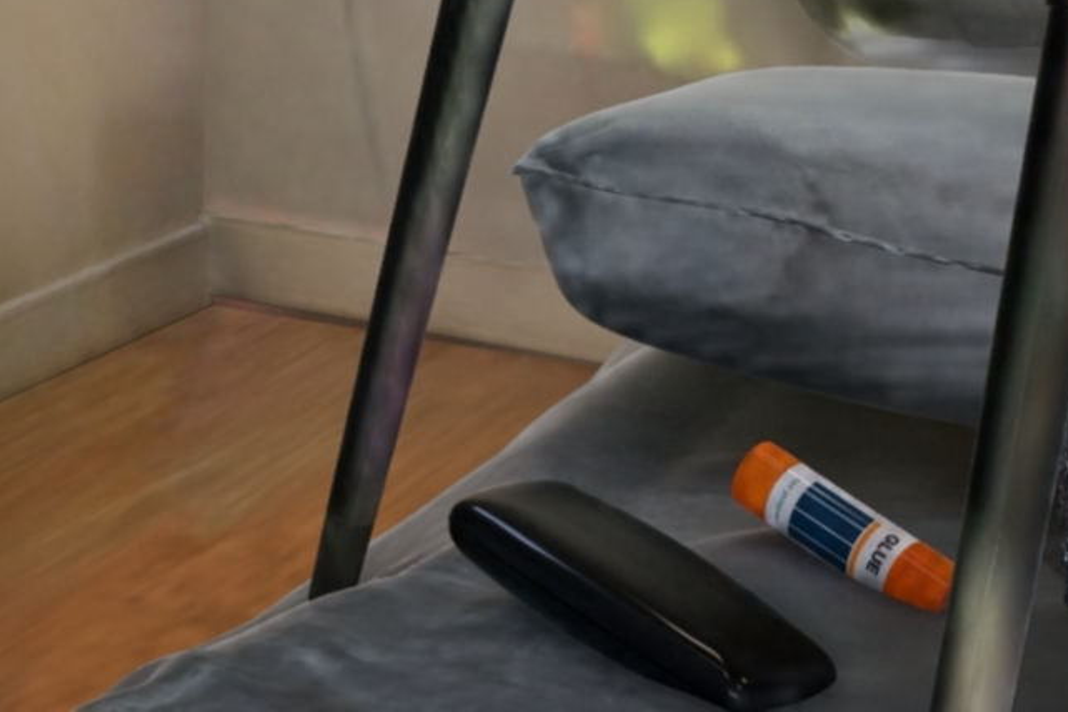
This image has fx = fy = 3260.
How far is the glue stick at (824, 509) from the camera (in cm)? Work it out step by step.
Real size ≈ 2.7 cm
Opposite edges: (801, 545), (839, 487)
Apparent size = √((839 − 801)² + (545 − 487)²) = 69 px
Depth = focal length × real size / apparent size = 3260 × 2.7 / 69 = 127.6 cm
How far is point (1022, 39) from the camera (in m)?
1.596
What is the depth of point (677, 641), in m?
1.168
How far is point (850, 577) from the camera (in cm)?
127.5
